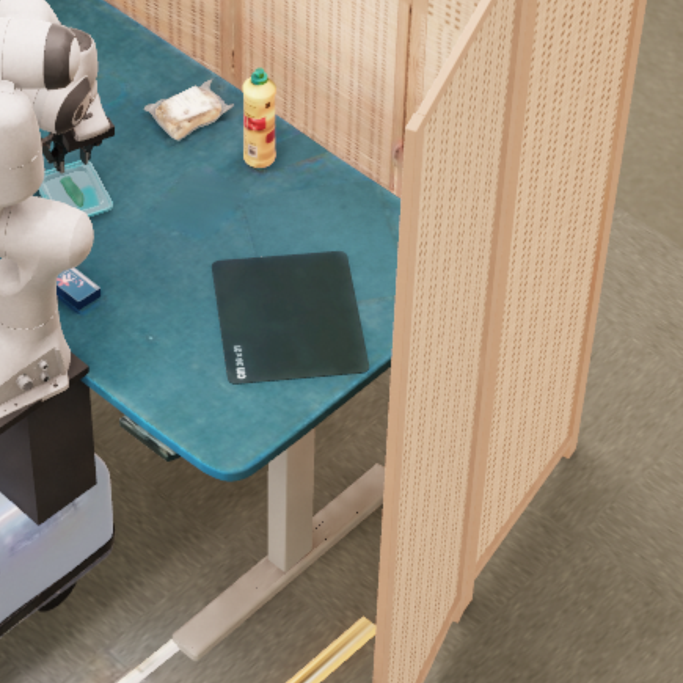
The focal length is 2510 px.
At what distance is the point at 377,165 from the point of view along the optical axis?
5083mm

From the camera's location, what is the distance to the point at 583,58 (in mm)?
4201

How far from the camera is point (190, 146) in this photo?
15.623 feet

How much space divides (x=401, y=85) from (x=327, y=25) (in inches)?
7.98

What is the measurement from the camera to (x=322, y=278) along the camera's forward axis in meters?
4.540

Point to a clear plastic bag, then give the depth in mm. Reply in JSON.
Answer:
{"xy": [203, 109], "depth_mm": 4779}

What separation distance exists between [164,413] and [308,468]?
56.3 centimetres

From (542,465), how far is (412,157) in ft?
5.794

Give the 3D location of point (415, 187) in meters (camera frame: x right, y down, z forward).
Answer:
(0.103, -0.215, 3.495)

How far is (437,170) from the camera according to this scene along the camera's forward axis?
3635 mm

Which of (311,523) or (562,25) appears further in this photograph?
(311,523)

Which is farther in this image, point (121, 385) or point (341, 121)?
point (341, 121)

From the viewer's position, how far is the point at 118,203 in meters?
4.658

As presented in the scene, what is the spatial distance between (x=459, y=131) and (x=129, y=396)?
3.084 feet

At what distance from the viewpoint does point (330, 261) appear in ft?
14.990

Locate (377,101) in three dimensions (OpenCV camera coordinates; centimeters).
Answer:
(7.1, -47.5, 495.8)

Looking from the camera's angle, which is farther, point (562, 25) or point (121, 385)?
point (121, 385)

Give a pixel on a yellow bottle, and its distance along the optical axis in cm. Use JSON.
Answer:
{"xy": [261, 129], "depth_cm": 464.9}

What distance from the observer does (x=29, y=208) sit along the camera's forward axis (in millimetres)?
4089
